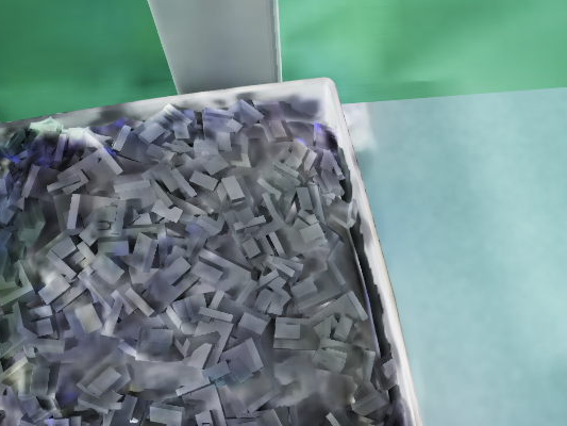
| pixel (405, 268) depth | 290 mm. |
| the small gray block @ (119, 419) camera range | 209 mm. |
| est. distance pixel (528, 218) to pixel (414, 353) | 83 mm. |
